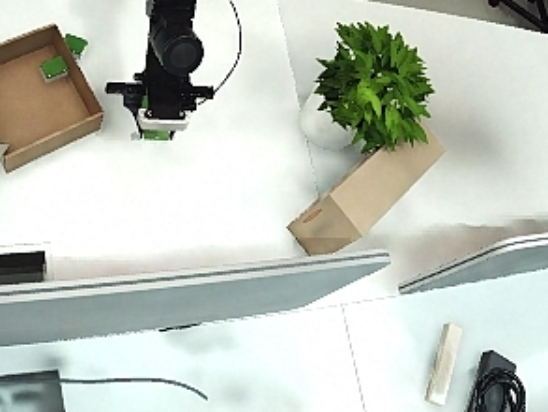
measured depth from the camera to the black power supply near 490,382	42.6in.
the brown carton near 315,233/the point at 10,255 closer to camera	The point at 10,255.
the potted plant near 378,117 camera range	38.3in.
